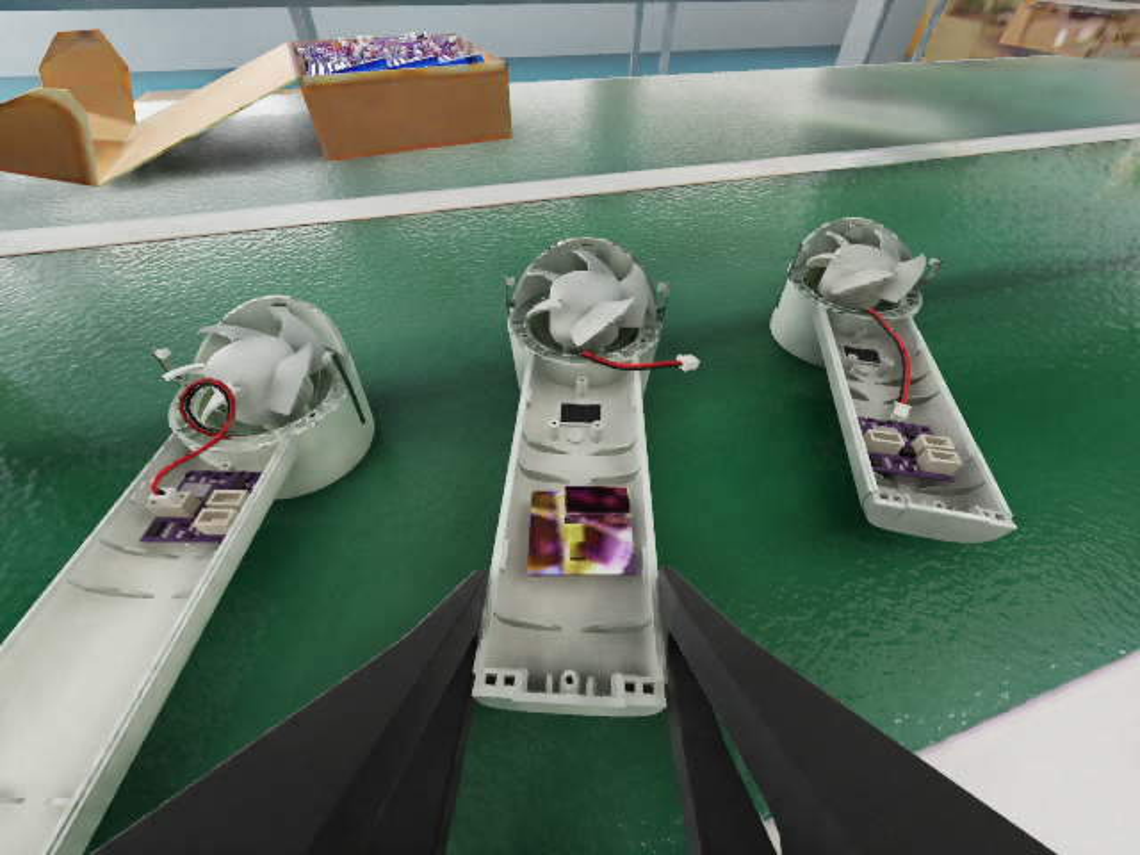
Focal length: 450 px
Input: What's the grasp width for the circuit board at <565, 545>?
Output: Close to 2.9 cm.
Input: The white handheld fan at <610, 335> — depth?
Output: The camera is 18.3 cm from the white handheld fan at <610, 335>.
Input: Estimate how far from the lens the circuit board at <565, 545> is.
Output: Around 12.1 cm.
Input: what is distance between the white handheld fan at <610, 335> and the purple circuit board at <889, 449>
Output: 11.1 cm or so.
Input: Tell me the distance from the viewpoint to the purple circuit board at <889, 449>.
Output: About 16.0 cm.
